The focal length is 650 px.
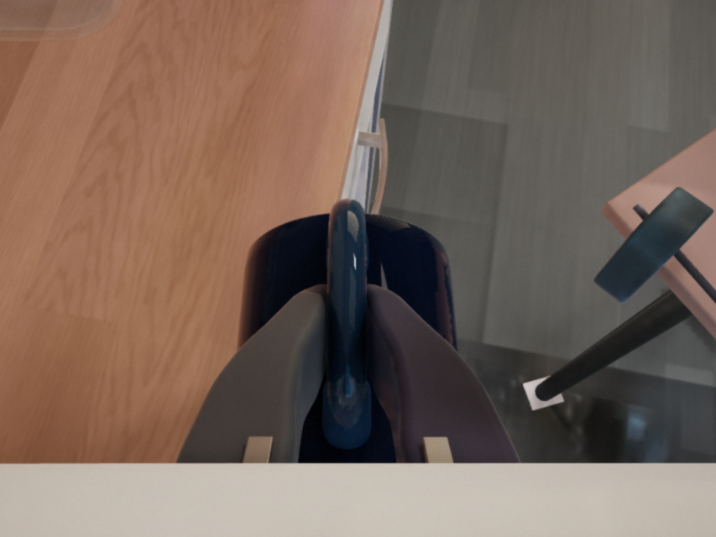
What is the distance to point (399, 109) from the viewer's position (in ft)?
4.825

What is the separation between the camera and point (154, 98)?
39.0cm

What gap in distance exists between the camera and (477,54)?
5.028 feet

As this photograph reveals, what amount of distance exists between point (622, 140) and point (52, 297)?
54.26 inches

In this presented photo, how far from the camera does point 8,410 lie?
0.322 metres

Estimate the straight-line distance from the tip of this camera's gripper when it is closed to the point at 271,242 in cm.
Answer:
5.2

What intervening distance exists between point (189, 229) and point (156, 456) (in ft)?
0.399

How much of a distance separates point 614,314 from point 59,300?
46.59 inches

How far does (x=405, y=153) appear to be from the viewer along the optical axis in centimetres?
143.1

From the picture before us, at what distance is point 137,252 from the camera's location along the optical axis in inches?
13.97

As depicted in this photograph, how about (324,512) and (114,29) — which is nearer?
(324,512)

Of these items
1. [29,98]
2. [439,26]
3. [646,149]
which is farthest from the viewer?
[439,26]

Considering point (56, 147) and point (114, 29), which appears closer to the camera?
point (56, 147)

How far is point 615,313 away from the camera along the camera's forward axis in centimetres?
131.5

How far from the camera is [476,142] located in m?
1.447

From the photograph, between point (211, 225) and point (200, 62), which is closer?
point (211, 225)

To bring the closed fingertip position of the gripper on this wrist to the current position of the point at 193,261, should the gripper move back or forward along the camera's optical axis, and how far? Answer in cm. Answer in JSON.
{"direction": "forward", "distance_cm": 15.4}

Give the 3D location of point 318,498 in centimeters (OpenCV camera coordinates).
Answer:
(-0.6, 3.3, 9.2)

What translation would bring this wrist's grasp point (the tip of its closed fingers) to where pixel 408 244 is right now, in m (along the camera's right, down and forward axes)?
(0.022, -0.021, 0.034)

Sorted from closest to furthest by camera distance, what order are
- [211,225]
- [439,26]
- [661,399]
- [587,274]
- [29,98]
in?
1. [211,225]
2. [29,98]
3. [661,399]
4. [587,274]
5. [439,26]

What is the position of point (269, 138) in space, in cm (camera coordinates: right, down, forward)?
(-5.2, -7.7, 38.3)

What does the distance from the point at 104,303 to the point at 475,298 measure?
1.042 metres

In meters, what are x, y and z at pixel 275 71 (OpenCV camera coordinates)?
(-0.051, -0.121, 0.400)

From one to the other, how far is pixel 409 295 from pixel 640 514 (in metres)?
0.138

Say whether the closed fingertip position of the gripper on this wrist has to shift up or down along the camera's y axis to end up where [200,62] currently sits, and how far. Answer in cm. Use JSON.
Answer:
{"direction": "up", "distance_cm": 13.9}

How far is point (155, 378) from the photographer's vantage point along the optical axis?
1.084 ft

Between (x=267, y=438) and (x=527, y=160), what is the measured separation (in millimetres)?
1401
